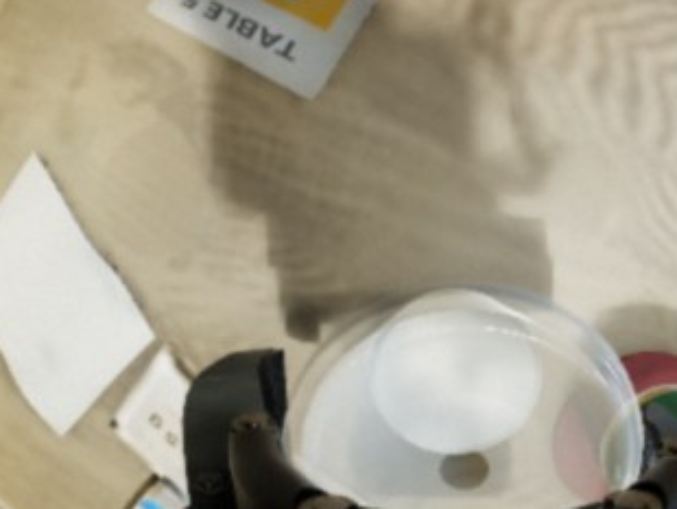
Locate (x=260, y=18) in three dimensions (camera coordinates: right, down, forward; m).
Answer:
(-0.042, -0.114, 0.231)

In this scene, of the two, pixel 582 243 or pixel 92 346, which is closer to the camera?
pixel 582 243

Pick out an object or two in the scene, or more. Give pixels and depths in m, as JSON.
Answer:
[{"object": "white paper sheet", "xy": [38, 271], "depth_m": 0.273}]

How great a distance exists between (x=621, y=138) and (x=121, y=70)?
26.1cm

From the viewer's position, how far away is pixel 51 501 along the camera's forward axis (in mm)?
299

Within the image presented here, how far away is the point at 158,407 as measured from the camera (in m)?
0.258

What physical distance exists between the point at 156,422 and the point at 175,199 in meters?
0.119

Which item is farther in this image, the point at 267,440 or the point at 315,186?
the point at 315,186

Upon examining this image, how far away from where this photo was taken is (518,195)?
21.6 cm

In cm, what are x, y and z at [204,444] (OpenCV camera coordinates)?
(-2.9, 4.0, 10.1)

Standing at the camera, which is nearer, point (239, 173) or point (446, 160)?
point (446, 160)

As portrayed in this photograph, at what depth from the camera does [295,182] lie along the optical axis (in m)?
0.237

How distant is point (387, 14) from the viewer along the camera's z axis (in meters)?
0.220

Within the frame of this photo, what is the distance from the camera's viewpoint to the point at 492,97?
0.214 m

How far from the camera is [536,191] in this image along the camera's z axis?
214mm

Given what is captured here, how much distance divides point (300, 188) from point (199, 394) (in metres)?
0.147

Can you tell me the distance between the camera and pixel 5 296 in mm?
279

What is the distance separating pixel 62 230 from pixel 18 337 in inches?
3.14
